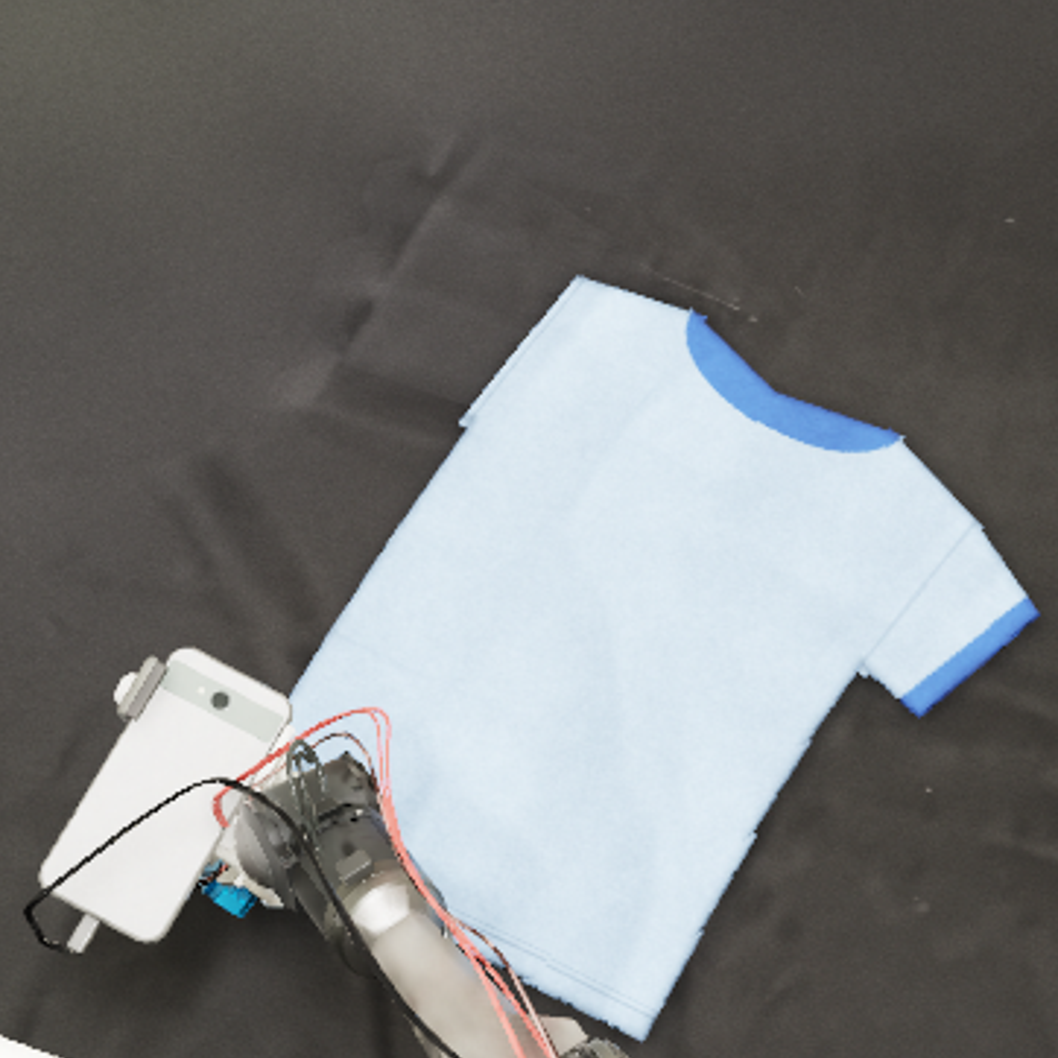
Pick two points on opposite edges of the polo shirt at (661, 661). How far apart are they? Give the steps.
True span ≈ 30.1 cm
Endpoints: (444, 459), (788, 779)
Span in the image = √((788 − 444)² + (779 − 459)²) = 470 px
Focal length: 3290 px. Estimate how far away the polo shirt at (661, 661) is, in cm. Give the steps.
Depth = focal length × true span / span in the image = 3290 × 30.1 / 470 = 210.7 cm
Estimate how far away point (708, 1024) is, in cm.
190.9
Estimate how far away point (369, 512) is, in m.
2.05
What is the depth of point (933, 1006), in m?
1.91
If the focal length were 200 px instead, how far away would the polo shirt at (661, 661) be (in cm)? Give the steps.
Depth = focal length × true span / span in the image = 200 × 30.1 / 470 = 12.8 cm
